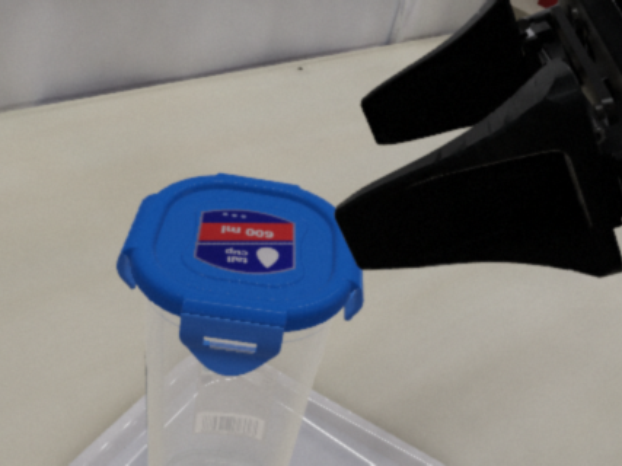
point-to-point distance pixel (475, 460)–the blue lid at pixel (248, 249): 9.3 inches
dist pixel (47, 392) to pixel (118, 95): 14.6 inches
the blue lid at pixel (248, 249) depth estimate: 10.3 inches
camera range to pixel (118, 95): 27.5 inches
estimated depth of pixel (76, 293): 18.7 inches
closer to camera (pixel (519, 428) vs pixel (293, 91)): pixel (519, 428)
